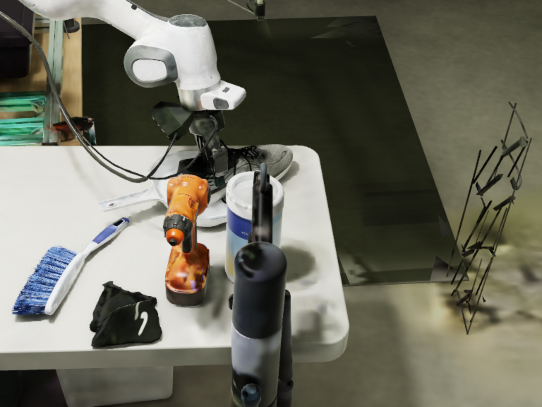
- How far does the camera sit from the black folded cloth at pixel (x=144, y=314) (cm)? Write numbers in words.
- one hundred forty-seven centimetres
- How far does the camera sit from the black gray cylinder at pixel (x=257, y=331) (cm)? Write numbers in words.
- one hundred twenty-six centimetres
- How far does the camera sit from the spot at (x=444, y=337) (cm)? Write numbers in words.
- two hundred sixty-two centimetres
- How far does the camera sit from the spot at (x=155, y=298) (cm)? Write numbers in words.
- one hundred fifty-three centimetres
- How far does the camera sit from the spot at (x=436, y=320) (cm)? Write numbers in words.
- two hundred sixty-eight centimetres
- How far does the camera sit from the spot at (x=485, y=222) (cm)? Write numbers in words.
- three hundred six centimetres
